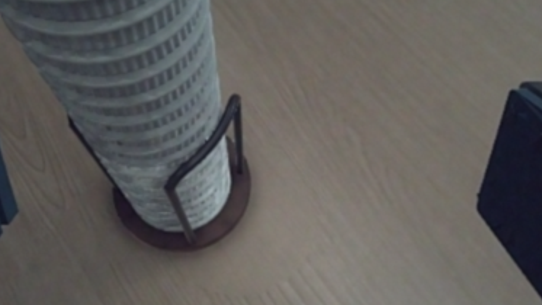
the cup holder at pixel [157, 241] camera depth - 0.34 m
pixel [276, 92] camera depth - 0.41 m
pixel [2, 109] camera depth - 0.40 m
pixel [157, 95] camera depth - 0.19 m
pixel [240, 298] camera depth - 0.34 m
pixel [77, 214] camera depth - 0.36 m
